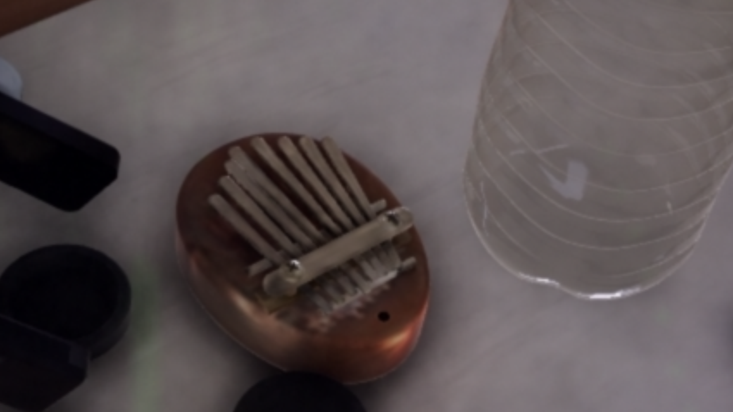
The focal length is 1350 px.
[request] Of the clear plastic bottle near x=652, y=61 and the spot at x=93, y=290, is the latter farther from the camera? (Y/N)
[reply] Y
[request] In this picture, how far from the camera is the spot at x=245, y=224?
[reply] It's roughly 12.4in from the lens.
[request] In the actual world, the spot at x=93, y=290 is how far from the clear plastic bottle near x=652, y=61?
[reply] Approximately 5.6in.
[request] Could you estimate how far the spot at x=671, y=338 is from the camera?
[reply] 13.3in, roughly.
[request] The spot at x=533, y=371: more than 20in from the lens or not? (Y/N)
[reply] N
